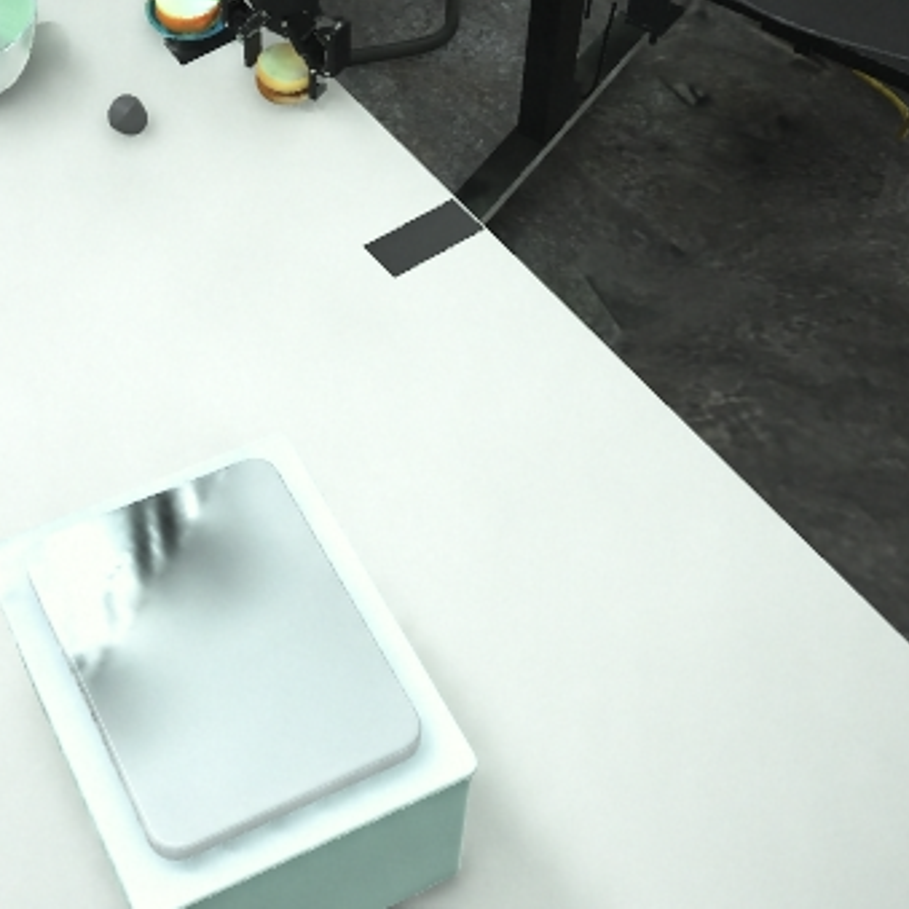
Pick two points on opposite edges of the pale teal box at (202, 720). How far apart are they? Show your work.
Real size ≈ 24.5 cm
Endpoints: (69, 777), (404, 634)
Size in the image = √((404 - 69)² + (777 - 634)²) = 364 px
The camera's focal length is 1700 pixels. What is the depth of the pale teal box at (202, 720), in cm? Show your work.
Distance from the camera = focal length × real size / size in the image = 1700 × 24.5 / 364 = 114.4 cm
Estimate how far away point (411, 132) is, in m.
2.811
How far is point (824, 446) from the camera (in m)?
2.428
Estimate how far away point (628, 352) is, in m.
2.535
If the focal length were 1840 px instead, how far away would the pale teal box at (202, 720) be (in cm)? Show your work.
Distance from the camera = focal length × real size / size in the image = 1840 × 24.5 / 364 = 123.8 cm
